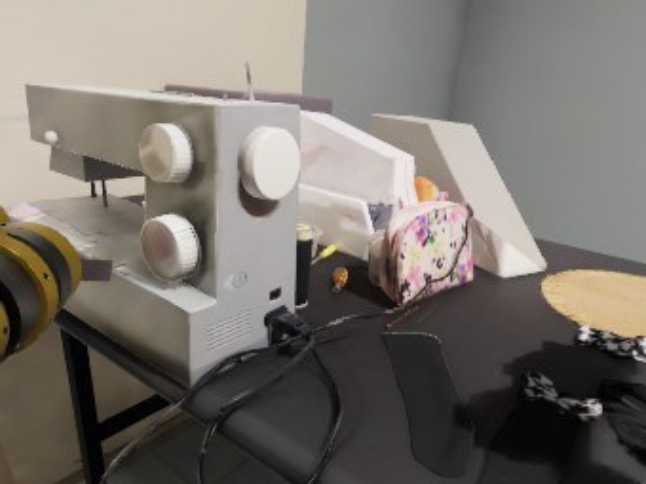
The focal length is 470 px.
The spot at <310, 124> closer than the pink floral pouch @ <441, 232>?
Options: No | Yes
No
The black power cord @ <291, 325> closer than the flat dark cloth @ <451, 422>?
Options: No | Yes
No
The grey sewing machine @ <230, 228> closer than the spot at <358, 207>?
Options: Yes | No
Yes
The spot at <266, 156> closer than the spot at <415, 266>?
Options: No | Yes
Yes
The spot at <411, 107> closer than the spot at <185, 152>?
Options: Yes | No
No
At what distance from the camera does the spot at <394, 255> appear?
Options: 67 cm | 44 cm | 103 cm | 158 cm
67 cm
